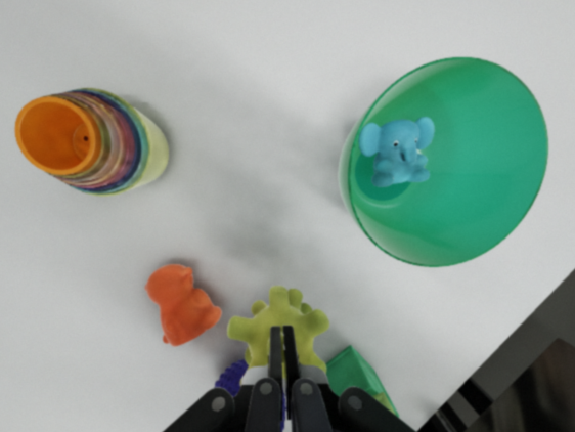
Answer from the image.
**Question:** When you look at this photo, can you tell me which of the two, the orange cup at x=55, y=135 or the point at x=301, y=148, is positioned farther away from the camera that took it?
**Answer:** The point at x=301, y=148

**Question:** Need the closer of the rainbow stacking cups at x=157, y=142 and the orange animal toy at x=183, y=320 to the camera.
**Answer:** The rainbow stacking cups

**Question:** What's the difference between how far the point at x=556, y=315 is and how far the blue animal toy at x=394, y=146 is from the camera?
**Answer:** 112.5 cm

**Question:** How far off is the point at x=94, y=307 from whoever took this picture?
**Answer:** 23.1 cm

